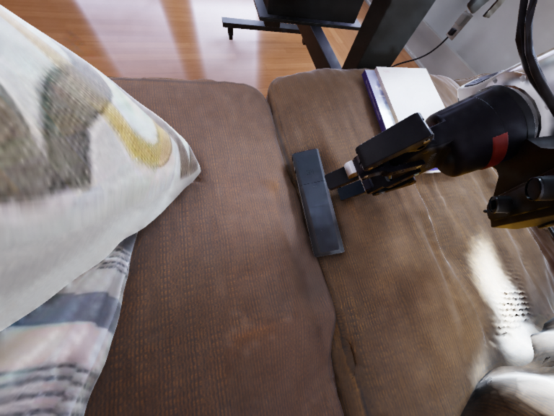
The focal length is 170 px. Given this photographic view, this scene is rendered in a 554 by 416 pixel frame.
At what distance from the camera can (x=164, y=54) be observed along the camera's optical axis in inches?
39.89

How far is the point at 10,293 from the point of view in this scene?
64mm

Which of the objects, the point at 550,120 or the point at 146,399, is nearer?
the point at 550,120

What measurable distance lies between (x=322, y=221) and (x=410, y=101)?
0.305m

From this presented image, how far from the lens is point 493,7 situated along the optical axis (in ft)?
1.426

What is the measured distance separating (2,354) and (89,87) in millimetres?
172

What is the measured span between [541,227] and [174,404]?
389mm

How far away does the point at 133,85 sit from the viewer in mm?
288

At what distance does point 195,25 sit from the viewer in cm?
116.3

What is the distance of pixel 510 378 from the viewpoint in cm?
21.1

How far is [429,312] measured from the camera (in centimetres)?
23.9

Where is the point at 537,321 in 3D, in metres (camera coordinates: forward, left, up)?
(0.268, -0.405, -0.177)

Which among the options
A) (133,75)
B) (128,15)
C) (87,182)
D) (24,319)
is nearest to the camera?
(87,182)

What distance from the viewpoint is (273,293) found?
0.716 feet

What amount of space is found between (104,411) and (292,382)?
0.601 feet

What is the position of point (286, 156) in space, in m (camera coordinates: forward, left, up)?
(0.317, -0.017, 0.095)

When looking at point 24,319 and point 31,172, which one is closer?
point 31,172
